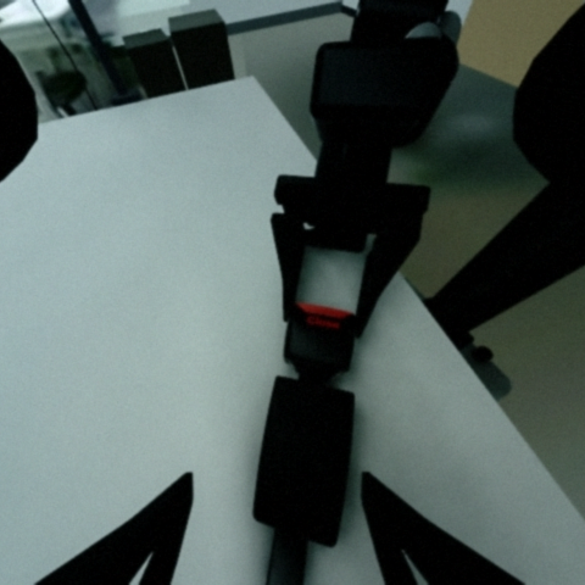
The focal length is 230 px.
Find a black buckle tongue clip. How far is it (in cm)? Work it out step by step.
Position in the image: (312, 347)
Edge pixels: (284, 337), (353, 351)
Apparent size = sqrt((353 - 284)^2 + (351 - 337)^2) = 70 px
True size ≈ 4.7 cm
Depth = focal length * true size / apparent size = 230 * 4.7 / 70 = 15.4 cm
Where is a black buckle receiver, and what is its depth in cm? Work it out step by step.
Position in the image: (283, 502)
Edge pixels: (257, 477), (346, 490)
Apparent size = sqrt((346 - 257)^2 + (490 - 477)^2) = 90 px
True size ≈ 4.6 cm
Depth = focal length * true size / apparent size = 230 * 4.6 / 90 = 11.8 cm
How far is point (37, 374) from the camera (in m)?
0.191
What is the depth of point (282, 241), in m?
0.159
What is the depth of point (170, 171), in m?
0.335
